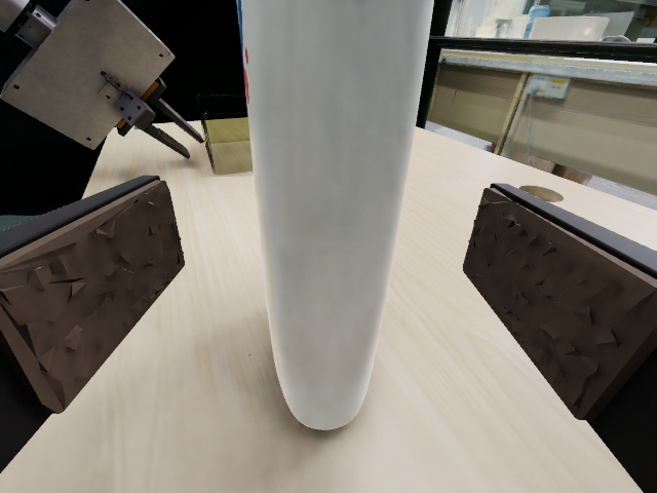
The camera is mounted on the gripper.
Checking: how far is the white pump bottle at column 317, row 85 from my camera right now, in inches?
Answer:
The white pump bottle at column 317, row 85 sits about 2.4 inches away.
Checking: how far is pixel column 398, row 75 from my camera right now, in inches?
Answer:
Pixel column 398, row 75 sits about 2.4 inches away.
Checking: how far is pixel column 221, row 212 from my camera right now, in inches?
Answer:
Pixel column 221, row 212 sits about 12.4 inches away.
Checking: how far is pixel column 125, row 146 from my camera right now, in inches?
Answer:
Pixel column 125, row 146 sits about 19.2 inches away.
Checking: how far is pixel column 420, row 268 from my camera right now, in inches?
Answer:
Pixel column 420, row 268 sits about 9.7 inches away.
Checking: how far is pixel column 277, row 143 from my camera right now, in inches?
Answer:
Pixel column 277, row 143 sits about 2.7 inches away.
